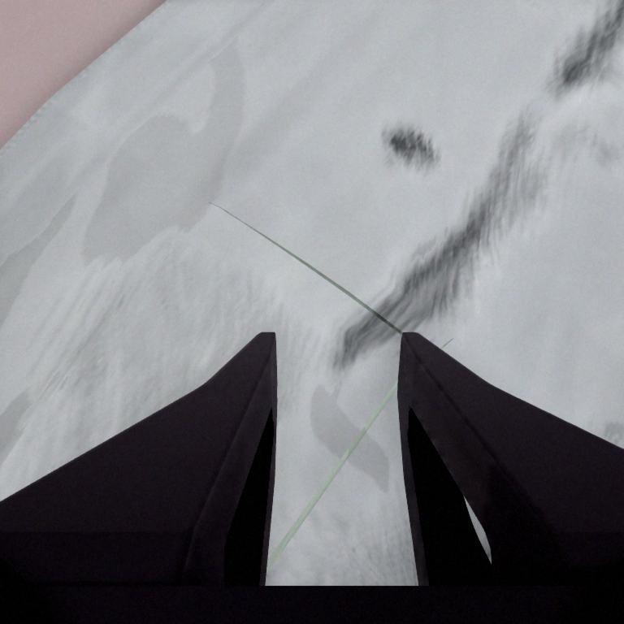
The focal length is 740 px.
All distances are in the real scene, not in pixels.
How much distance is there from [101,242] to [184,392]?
2.18 inches

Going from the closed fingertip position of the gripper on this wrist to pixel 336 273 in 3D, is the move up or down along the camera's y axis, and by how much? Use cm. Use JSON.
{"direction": "up", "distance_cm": 2.0}

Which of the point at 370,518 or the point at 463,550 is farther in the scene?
the point at 370,518

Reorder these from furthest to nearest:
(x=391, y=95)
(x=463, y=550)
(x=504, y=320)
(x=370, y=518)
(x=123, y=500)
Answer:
1. (x=391, y=95)
2. (x=504, y=320)
3. (x=370, y=518)
4. (x=463, y=550)
5. (x=123, y=500)

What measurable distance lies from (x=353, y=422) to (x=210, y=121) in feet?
0.344

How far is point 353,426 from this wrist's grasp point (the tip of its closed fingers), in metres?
0.064

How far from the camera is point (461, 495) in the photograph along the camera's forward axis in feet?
0.382

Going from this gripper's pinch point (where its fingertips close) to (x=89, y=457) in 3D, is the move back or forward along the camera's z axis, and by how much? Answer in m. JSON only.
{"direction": "back", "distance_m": 0.062}

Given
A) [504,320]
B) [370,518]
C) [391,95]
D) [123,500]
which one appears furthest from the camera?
[391,95]

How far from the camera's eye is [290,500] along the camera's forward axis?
0.188 metres

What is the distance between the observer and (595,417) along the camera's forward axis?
0.696ft

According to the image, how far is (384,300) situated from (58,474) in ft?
0.468

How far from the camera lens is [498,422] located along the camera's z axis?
84 mm

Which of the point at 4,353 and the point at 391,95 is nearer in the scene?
the point at 4,353

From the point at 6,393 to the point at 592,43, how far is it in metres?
0.215

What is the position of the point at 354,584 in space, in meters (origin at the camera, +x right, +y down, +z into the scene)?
(0.011, 0.067, 0.183)

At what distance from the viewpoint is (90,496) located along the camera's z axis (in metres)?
0.065

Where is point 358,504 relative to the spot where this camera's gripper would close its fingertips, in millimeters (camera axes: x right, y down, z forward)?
(7, 41, 56)

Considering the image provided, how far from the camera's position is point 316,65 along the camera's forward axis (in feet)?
0.789

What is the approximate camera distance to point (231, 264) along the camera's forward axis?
0.689 ft

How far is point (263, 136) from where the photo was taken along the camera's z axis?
0.229m

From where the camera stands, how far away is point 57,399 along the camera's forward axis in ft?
0.684

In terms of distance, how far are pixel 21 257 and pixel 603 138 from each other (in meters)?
0.186

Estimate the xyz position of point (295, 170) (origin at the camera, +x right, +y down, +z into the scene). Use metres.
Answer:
(-0.005, -0.042, 0.220)

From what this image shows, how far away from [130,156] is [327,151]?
0.061m

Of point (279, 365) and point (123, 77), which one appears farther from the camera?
point (123, 77)

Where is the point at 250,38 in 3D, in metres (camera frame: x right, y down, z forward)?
(-0.020, -0.091, 0.246)
